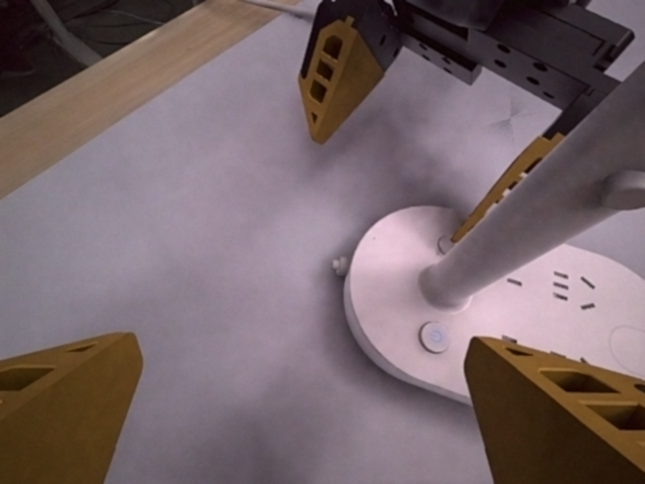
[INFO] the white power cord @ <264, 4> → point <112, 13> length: 142.7 cm
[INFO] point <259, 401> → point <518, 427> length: 13.3 cm
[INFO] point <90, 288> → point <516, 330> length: 23.8 cm
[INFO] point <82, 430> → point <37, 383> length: 1.6 cm
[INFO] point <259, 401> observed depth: 17.0 cm
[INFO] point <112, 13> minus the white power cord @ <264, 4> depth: 97.4 cm
